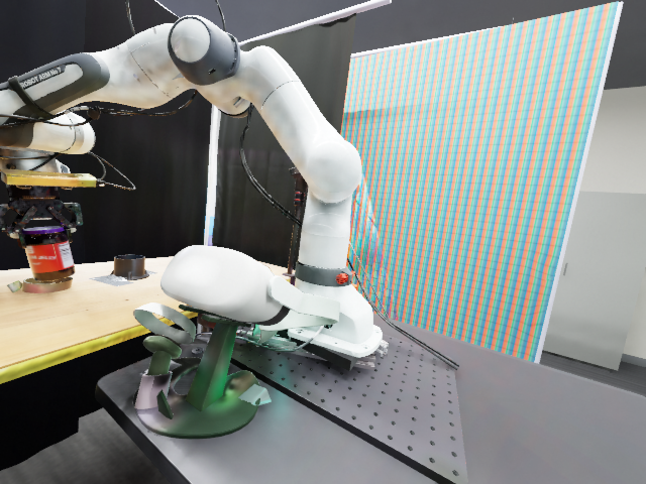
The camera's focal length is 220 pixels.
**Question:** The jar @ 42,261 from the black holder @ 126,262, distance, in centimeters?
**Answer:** 17.9 centimeters

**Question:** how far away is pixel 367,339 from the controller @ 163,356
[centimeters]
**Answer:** 34.5 centimeters

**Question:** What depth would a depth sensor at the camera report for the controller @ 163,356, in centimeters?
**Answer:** 31.6 centimeters

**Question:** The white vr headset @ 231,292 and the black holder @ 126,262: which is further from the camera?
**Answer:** the black holder

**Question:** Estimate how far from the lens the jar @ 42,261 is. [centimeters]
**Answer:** 54.5 centimeters

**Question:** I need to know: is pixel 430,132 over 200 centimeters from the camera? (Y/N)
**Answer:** N

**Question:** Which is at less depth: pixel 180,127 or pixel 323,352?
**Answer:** pixel 323,352

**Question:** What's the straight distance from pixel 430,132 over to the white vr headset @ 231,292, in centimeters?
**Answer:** 124.0 centimeters

